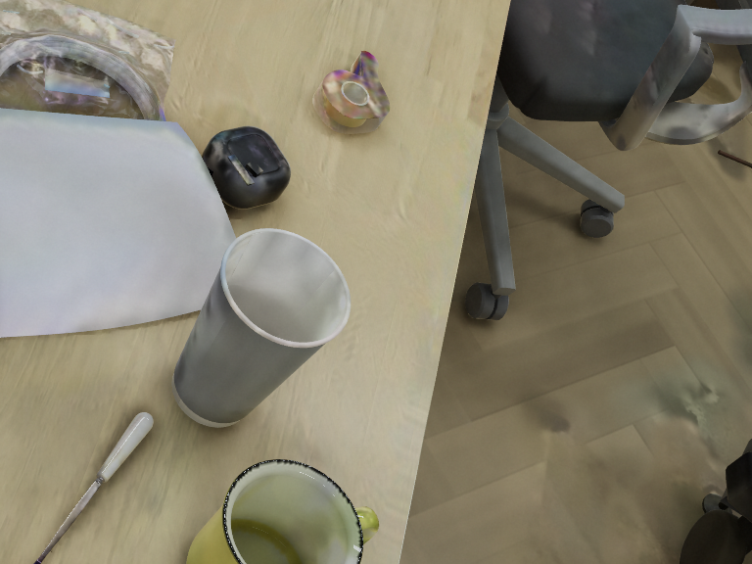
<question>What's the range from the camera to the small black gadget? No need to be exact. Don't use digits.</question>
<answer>Forty-four inches</answer>
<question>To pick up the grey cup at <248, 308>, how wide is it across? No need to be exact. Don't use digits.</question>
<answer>Three inches</answer>
